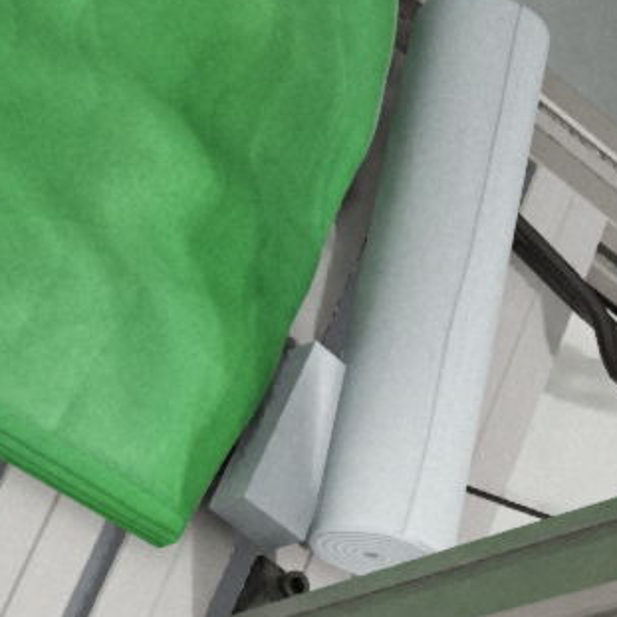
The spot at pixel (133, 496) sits 83.8 centimeters from the camera.
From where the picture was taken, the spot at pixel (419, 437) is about 87.2 centimeters away.
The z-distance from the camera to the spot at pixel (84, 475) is 83.2 centimeters.
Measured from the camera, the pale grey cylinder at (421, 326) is 88.7 centimeters away.
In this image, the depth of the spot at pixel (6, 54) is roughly 82.3 centimeters.
